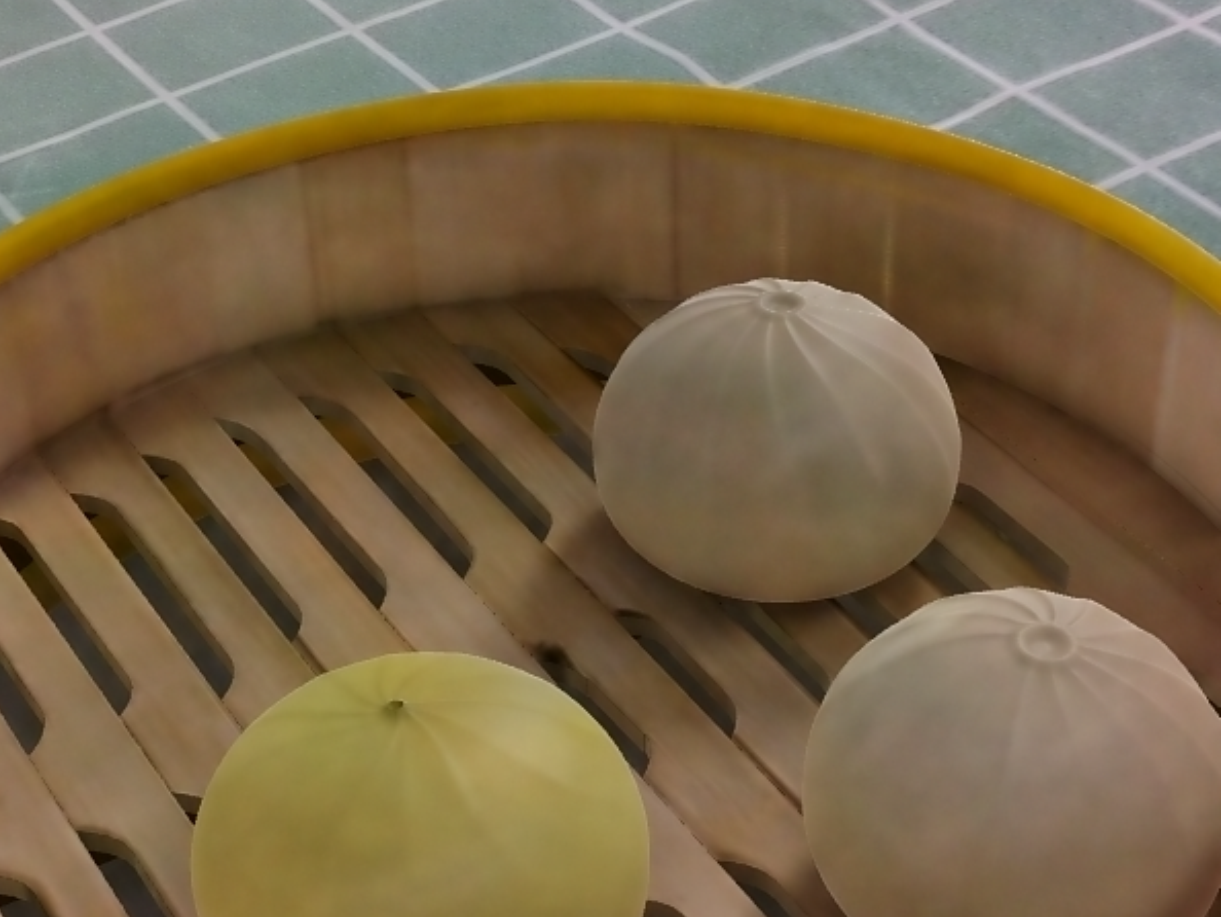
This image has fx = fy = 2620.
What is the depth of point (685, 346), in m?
0.36
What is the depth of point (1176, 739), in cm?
30.0
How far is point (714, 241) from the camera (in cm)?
42.6
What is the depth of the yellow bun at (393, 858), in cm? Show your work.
Physical size ≈ 5.3 cm
Edges: (191, 858), (649, 858)
Apparent size = 649 − 191 = 458 px
Depth = focal length × physical size / apparent size = 2620 × 5.3 / 458 = 30.3 cm
